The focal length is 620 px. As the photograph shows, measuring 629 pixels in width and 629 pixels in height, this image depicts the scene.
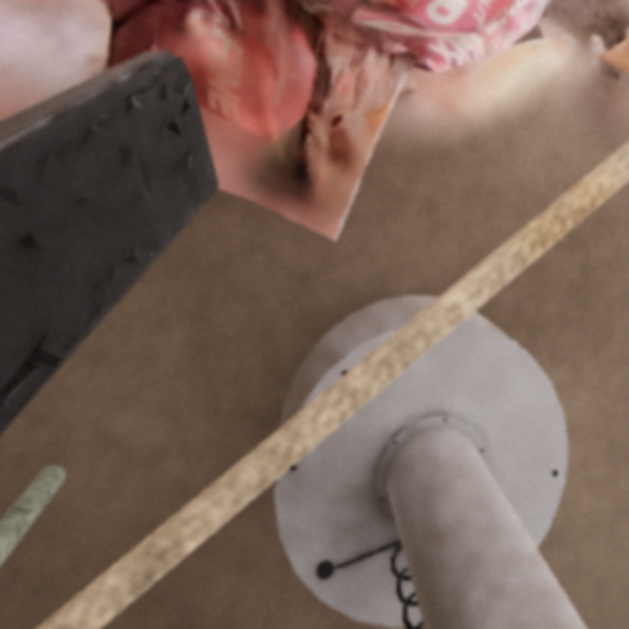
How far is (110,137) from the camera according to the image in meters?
0.08

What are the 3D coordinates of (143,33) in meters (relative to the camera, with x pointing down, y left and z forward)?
(-0.365, 0.221, 0.826)

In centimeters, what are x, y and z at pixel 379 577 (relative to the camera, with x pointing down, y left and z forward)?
(41.3, -12.8, 120.1)

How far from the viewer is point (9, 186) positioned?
0.222 ft

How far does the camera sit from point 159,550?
0.64 m

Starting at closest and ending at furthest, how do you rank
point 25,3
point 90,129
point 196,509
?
point 90,129 < point 196,509 < point 25,3

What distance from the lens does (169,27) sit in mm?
826

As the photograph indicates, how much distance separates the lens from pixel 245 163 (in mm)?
875

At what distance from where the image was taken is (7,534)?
3.980 ft

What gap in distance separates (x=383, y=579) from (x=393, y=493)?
19.9 cm

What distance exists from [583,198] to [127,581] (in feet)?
1.67

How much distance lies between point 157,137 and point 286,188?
2.772 feet

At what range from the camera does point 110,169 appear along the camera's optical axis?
0.08m

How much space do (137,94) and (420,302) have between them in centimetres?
118.8

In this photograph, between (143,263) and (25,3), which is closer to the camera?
(143,263)

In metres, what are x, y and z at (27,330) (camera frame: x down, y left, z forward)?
(0.000, 0.026, 0.073)

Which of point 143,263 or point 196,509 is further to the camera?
point 196,509

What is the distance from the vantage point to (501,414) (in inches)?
45.27

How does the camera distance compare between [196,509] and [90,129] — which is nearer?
[90,129]

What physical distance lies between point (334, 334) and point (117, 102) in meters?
1.20

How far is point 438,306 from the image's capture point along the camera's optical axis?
60.3cm

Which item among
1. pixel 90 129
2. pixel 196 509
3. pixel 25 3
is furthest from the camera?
pixel 25 3

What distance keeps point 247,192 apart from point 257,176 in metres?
0.03
